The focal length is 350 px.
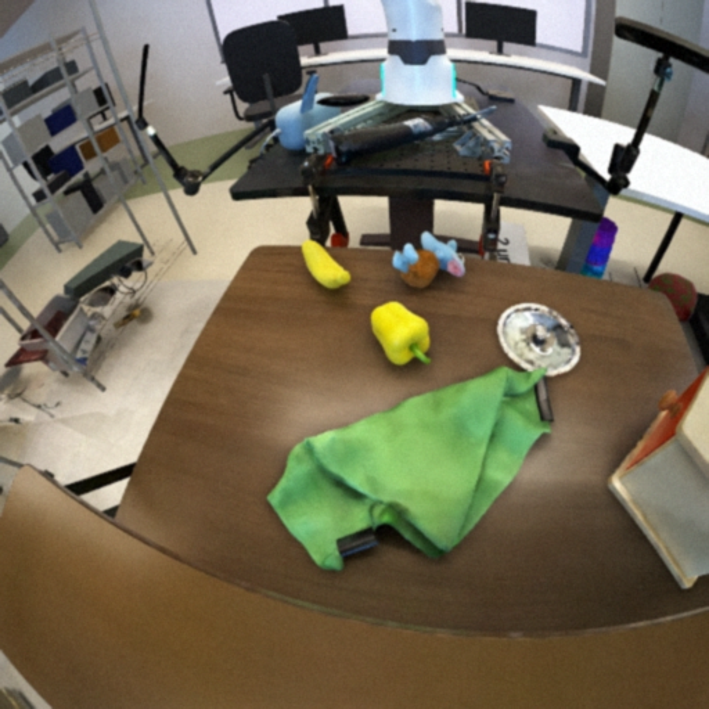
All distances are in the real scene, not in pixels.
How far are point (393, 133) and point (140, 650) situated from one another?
24.29 inches

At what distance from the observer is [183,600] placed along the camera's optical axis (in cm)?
12.1

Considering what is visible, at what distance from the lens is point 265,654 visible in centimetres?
10.7

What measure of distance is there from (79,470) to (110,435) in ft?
0.69

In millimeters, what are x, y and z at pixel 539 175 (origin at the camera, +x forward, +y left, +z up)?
(461, -301, 292)

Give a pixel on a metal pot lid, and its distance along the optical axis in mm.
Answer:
(558,351), 327 mm

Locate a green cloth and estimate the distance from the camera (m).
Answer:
[485, 421], 0.282 m

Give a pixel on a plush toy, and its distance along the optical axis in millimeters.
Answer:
(423,267), 374 millimeters

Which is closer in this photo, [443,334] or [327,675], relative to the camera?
[327,675]

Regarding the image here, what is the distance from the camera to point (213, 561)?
242mm

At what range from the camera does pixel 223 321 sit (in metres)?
0.40

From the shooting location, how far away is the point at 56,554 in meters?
0.13

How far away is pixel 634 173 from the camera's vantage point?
21.71 inches

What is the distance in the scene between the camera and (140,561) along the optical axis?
13.2 centimetres

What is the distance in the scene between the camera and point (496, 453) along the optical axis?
0.28m

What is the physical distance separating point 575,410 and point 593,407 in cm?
2.3

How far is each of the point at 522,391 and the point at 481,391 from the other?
0.151 ft

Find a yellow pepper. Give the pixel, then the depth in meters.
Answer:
[387,321], 0.324 meters

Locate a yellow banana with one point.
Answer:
(321, 263)

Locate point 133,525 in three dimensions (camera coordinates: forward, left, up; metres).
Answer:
(0.261, 0.214, -0.165)

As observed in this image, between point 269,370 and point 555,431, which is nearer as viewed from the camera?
point 555,431

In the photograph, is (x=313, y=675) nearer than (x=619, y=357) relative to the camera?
Yes
